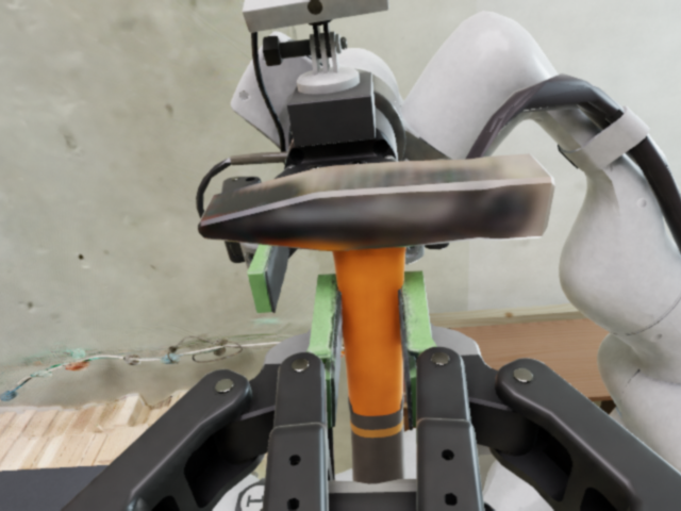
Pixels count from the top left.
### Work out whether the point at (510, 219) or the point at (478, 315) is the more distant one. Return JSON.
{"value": "point at (478, 315)"}

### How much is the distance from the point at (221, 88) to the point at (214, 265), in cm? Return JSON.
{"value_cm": 38.1}

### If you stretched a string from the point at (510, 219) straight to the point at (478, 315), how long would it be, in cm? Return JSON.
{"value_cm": 99.5}

